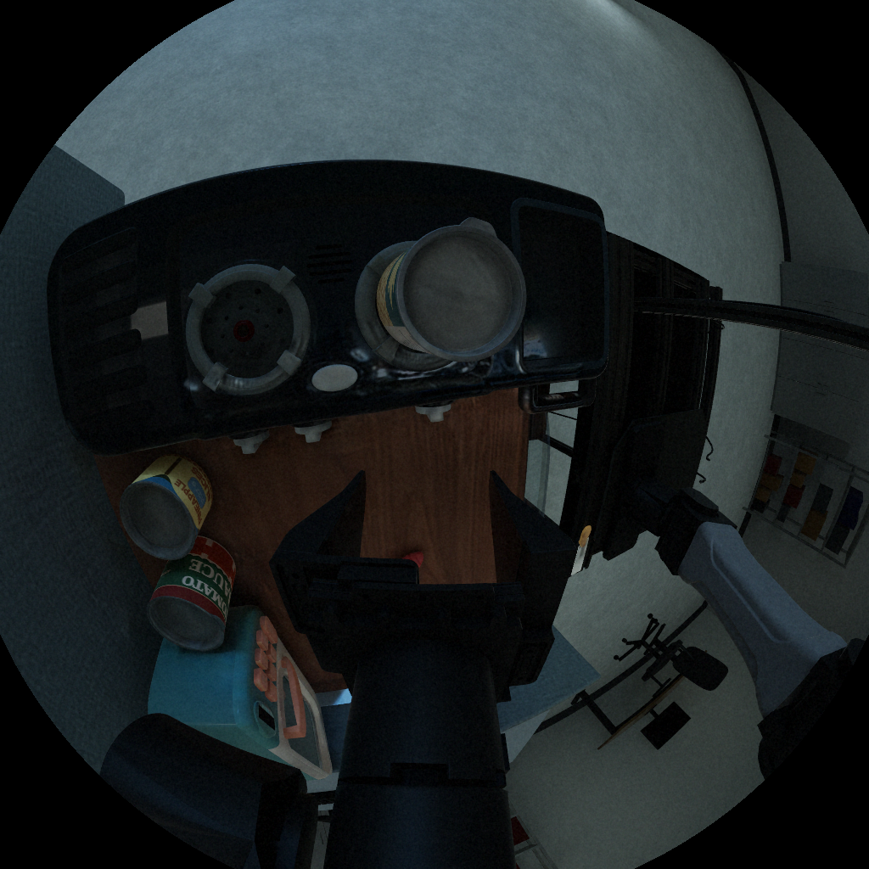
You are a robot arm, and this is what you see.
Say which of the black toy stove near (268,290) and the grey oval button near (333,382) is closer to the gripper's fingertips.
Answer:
The grey oval button.
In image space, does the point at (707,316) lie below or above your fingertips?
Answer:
Above.
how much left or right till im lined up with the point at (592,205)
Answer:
Right: 14.2 cm.
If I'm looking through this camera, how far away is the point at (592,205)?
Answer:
About 21.5 cm.
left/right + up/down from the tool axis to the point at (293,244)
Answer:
Left: 8.1 cm, then up: 14.4 cm.
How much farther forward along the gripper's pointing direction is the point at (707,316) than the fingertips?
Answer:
About 11.8 cm.
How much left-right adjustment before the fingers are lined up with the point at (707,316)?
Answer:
Right: 31.2 cm.
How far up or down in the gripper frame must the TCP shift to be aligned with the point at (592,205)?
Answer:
Up: 20.7 cm.
